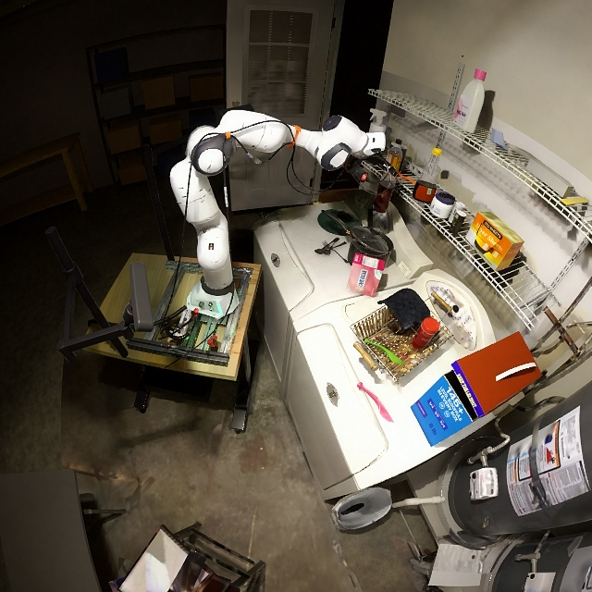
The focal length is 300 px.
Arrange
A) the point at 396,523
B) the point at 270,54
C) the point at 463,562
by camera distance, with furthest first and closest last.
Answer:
the point at 270,54
the point at 396,523
the point at 463,562

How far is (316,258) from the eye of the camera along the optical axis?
1.36 meters

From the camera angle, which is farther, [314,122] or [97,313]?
[314,122]

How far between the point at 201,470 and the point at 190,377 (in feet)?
1.84

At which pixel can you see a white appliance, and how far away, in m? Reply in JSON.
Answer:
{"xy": [334, 414], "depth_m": 0.958}

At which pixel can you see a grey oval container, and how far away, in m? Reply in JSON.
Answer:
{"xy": [347, 515], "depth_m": 1.358}

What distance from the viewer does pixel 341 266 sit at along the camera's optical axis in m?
1.33

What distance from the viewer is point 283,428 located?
1.71 meters

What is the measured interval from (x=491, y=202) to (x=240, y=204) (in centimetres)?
221.9

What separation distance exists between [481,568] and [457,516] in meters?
0.35

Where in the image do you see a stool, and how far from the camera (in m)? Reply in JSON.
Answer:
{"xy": [188, 573], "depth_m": 0.608}

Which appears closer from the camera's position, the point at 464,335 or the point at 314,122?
the point at 464,335

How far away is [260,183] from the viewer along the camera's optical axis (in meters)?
2.65

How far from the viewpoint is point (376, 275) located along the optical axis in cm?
113.4

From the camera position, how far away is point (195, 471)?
148.6cm

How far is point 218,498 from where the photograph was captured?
1.40 meters

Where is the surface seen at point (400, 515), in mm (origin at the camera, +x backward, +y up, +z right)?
(-1367, -1280, 607)

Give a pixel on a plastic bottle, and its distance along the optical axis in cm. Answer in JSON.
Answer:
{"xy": [421, 186], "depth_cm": 114.0}

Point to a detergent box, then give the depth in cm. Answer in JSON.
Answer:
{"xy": [495, 375], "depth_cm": 68.3}

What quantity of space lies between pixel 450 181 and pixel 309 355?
3.593 ft

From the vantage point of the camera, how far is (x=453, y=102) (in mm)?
1086

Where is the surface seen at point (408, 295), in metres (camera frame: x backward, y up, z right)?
(-1.096, 0.002, 0.427)
